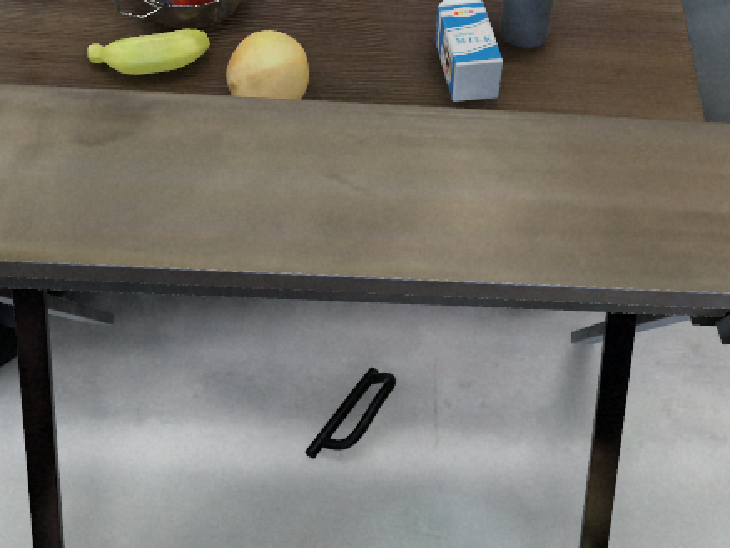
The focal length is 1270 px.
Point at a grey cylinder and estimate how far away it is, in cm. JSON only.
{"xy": [535, 20], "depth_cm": 107.6}
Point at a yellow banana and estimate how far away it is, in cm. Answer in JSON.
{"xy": [124, 59], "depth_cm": 101.8}
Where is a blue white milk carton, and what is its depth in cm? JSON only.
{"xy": [468, 59], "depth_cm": 102.0}
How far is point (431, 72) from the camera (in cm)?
106.7
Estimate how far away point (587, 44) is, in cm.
110.8
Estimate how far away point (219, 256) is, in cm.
74.9
